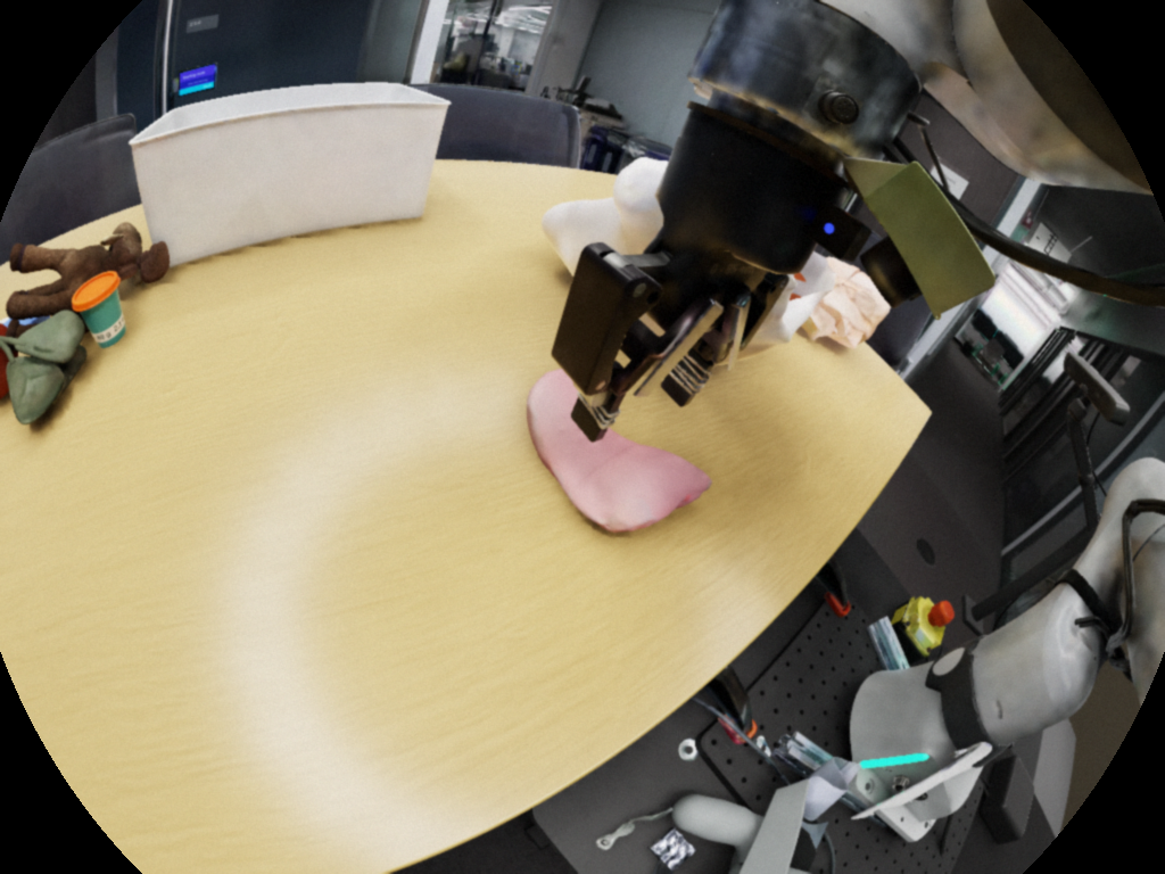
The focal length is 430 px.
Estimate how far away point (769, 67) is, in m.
0.092
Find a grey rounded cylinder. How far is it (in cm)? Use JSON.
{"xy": [742, 826], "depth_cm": 22.3}
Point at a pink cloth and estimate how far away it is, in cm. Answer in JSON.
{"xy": [614, 483], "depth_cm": 26.7}
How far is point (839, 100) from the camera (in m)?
0.084
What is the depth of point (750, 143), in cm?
11.6
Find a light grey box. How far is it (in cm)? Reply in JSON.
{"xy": [770, 846], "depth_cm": 19.6}
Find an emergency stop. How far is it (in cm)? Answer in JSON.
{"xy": [908, 624], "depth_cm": 41.6}
